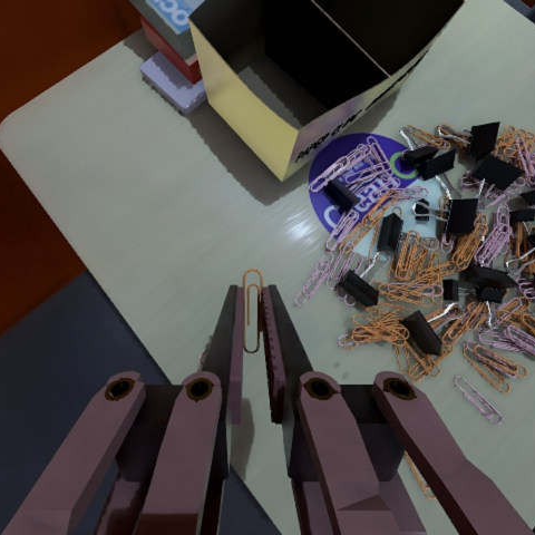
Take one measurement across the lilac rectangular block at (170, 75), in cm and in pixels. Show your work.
True size: about 7.7 cm
Edge pixels: (150, 57), (200, 103)
Size in pixels = sqrt((200 - 150)^2 + (103 - 57)^2) = 68 px
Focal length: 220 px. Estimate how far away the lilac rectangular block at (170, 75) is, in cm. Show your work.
Distance from the camera = focal length * true size / size in pixels = 220 * 7.7 / 68 = 24.9 cm
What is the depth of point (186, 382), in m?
0.052
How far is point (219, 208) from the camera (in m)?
0.218
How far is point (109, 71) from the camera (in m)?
0.246
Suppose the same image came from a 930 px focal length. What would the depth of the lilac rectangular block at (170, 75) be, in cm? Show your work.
Distance from the camera = focal length * true size / size in pixels = 930 * 7.7 / 68 = 105.3 cm
